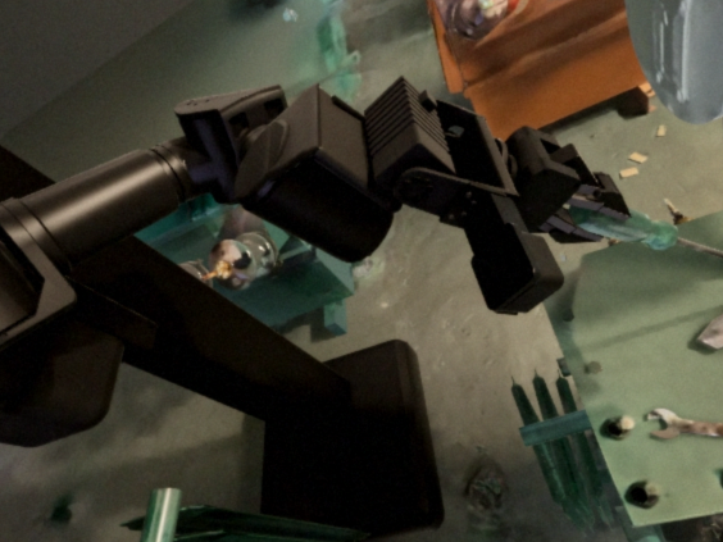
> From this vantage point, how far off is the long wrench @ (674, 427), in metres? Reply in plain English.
About 0.526 metres from the camera.
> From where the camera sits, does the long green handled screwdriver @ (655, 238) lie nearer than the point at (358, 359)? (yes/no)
yes
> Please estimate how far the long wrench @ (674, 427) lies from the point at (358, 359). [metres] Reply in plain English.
Approximately 1.049 metres.
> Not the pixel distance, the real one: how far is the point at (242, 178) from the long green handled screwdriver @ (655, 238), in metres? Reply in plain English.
Approximately 0.396 metres.
